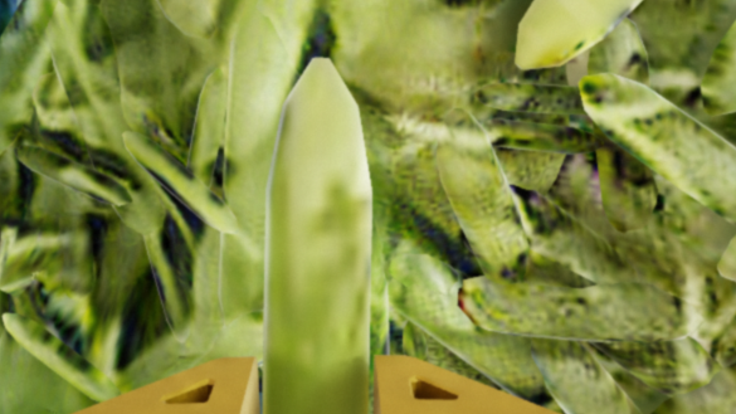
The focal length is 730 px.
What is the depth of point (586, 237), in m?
0.13
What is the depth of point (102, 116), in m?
0.14
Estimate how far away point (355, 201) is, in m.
0.09
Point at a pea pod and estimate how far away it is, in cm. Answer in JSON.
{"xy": [315, 298], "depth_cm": 8.7}
